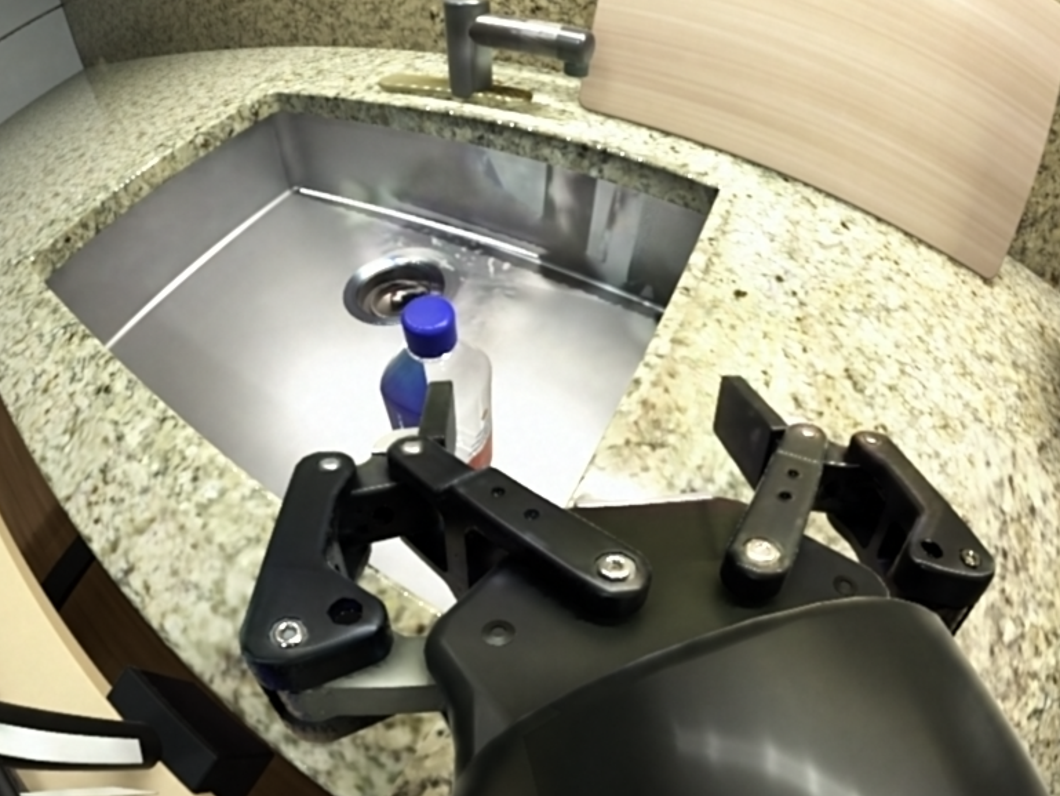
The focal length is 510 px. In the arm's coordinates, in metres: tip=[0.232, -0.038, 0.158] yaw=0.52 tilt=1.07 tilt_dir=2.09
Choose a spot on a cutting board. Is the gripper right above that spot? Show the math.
Cutting board: pixel (778, 2)
Going straight down, the gripper lands at: (539, 575)
Offset right in the picture ≈ 0.231 m
Offset up in the picture ≈ 0.353 m
Picture right, in the arm's axes = (cos(yaw), sin(yaw)) = (cos(0.52), sin(0.52)) = (0.868, 0.497)
Picture up, in the arm's axes = (-sin(yaw), cos(yaw)) = (-0.497, 0.868)
Move = offset right * picture right + offset up * picture up = 0.231 * (0.868, 0.497) + 0.353 * (-0.497, 0.868) = (0.025, 0.421) m
New position = tip + move = (0.232, -0.038) + (0.025, 0.421) = (0.257, 0.383) m
Distance to move = sqrt(0.025^2 + 0.421^2) = 0.422 m
Lined up (within 0.02 m)? 0.422 >= 0.02, so no
